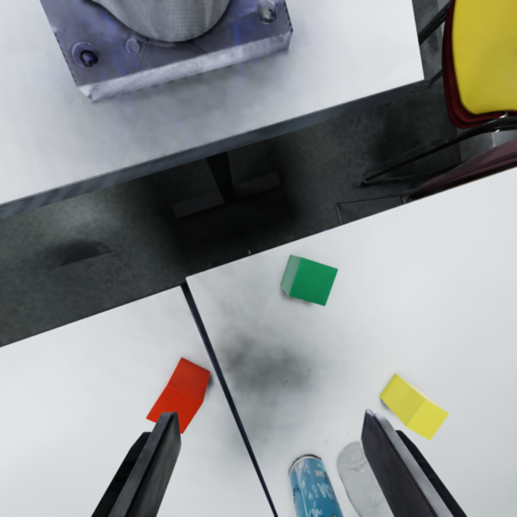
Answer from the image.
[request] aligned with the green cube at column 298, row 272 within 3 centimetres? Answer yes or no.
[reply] no
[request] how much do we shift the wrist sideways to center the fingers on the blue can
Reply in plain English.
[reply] In the left-right direction, the blue can is displaced from the claw by 6.4 centimetres to the right.
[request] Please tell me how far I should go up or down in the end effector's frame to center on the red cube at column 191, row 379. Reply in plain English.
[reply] The gripper's vertical error to the red cube at column 191, row 379, expressed in its own frame, is 10.9 centimetres down.
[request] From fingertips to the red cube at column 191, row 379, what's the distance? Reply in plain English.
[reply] The straight-line distance between the gripper tips and the red cube at column 191, row 379 is 18.5 centimetres.
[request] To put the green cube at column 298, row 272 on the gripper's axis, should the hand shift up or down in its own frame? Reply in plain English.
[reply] In gripper coordinates, the vertical direction toward the green cube at column 298, row 272 is up.
